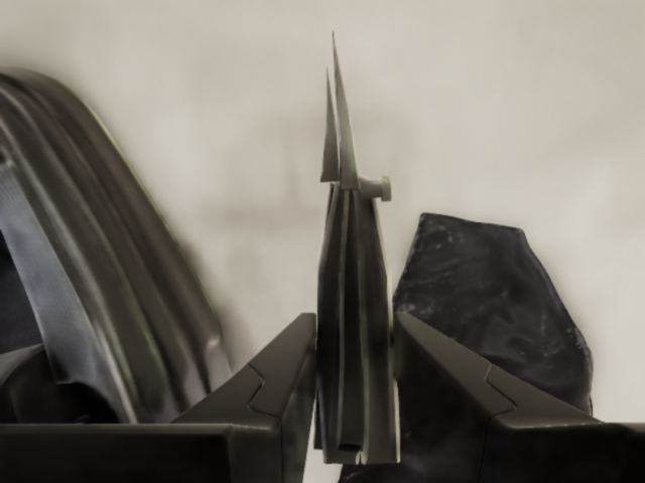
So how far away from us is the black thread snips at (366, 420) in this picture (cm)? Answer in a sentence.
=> The black thread snips at (366, 420) lies at roughly 10.6 cm from the camera.
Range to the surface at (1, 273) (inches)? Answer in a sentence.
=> The surface at (1, 273) lies at roughly 5.8 in from the camera.
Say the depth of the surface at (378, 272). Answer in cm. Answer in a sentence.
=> The surface at (378, 272) appears at a camera distance of 9.4 cm.
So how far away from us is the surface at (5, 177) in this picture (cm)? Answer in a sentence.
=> The distance between the lens and the surface at (5, 177) is 11.5 cm.
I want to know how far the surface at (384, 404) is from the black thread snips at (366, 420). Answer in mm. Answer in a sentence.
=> distance from the surface at (384, 404) to the black thread snips at (366, 420) is roughly 7 mm
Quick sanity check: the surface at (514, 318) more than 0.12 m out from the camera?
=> Yes
